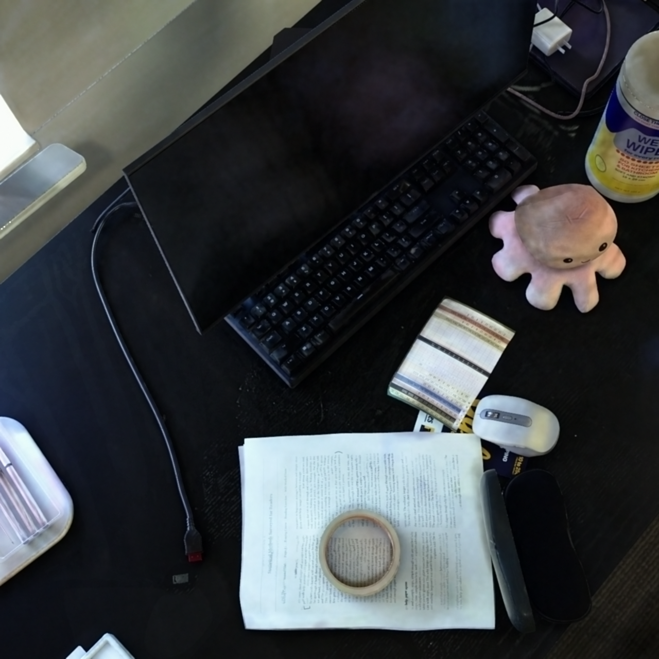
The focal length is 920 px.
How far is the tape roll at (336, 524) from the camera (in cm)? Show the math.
True size: about 9.3 cm
Edge pixels: (329, 582), (389, 522)
Size in pixels = sqrt((389 - 329)^2 + (582 - 522)^2) = 85 px
Distance = focal length * true size / size in pixels = 920 * 9.3 / 85 = 100.7 cm
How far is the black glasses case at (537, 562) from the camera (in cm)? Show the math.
True size: about 15.9 cm
Edge pixels: (513, 476), (554, 622)
Size in pixels = sqrt((554 - 513)^2 + (622 - 476)^2) = 152 px
Distance = focal length * true size / size in pixels = 920 * 15.9 / 152 = 96.2 cm
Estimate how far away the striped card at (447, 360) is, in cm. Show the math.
True size: about 9.9 cm
Edge pixels: (414, 340), (484, 383)
Size in pixels = sqrt((484 - 414)^2 + (383 - 340)^2) = 82 px
Distance = focal length * true size / size in pixels = 920 * 9.9 / 82 = 111.1 cm
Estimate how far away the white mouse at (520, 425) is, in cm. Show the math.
True size: about 9.8 cm
Edge pixels: (476, 408), (556, 440)
Size in pixels = sqrt((556 - 476)^2 + (440 - 408)^2) = 86 px
Distance = focal length * true size / size in pixels = 920 * 9.8 / 86 = 104.8 cm
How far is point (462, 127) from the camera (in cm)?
121.3
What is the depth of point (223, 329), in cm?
115.3
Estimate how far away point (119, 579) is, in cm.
104.1
